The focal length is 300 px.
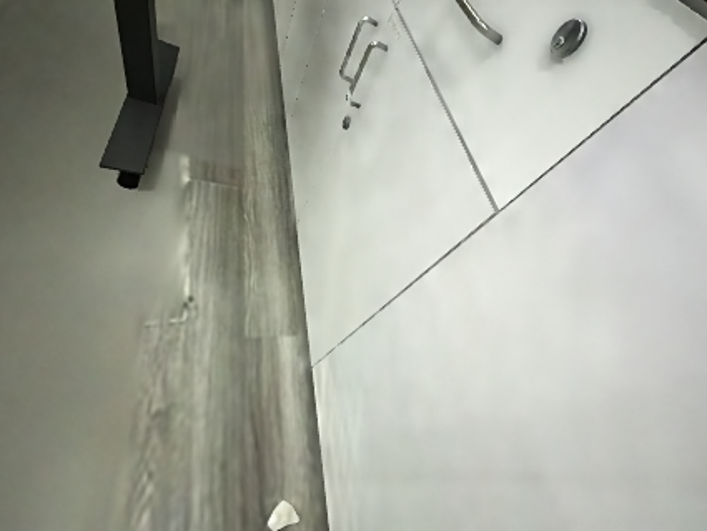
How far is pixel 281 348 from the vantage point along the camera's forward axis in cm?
79.6

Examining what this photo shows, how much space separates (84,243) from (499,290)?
884mm

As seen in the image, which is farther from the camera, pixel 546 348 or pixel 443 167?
pixel 443 167

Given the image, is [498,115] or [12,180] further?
[12,180]

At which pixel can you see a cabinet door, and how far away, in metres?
(410,188), 0.387 metres

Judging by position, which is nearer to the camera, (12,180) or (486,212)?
(486,212)

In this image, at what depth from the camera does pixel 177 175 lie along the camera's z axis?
3.066ft

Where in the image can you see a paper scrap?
(285, 515)

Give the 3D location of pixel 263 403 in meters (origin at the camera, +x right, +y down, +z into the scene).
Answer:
(-0.199, 0.317, 0.717)

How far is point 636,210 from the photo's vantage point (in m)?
0.170

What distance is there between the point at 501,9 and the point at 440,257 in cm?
24.5

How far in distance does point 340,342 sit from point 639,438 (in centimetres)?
44.0

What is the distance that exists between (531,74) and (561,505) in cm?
33.5

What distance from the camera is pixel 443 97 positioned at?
0.342 m

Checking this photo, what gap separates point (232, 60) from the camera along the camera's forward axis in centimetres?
132.5

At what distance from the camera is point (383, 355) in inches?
16.70

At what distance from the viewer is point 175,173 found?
93.5cm

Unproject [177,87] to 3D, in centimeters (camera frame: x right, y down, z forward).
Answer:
(-60.1, -61.8, 111.5)

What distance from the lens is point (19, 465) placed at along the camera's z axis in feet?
1.783
